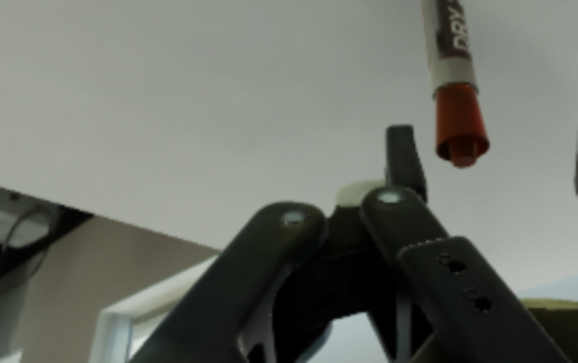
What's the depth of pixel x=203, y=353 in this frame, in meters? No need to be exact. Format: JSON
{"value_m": 0.09}
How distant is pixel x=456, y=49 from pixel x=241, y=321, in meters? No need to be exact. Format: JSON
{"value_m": 0.16}
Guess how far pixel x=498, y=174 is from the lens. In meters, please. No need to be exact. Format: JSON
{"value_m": 0.47}
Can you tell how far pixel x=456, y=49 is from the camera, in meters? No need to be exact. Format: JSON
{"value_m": 0.22}
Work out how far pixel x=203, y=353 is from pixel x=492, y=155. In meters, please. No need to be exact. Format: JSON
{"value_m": 0.39}
